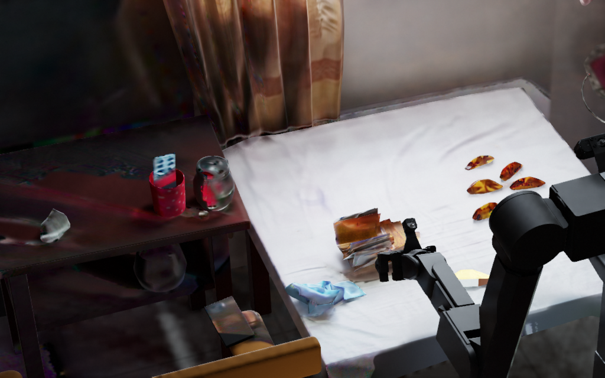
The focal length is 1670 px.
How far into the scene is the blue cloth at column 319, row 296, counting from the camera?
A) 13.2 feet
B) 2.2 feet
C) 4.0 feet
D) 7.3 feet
A
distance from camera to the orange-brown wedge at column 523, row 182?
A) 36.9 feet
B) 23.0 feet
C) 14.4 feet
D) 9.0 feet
C
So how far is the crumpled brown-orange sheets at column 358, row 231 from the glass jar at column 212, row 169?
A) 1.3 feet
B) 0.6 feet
A
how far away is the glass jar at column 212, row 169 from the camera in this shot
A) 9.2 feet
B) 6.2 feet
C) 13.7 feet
C
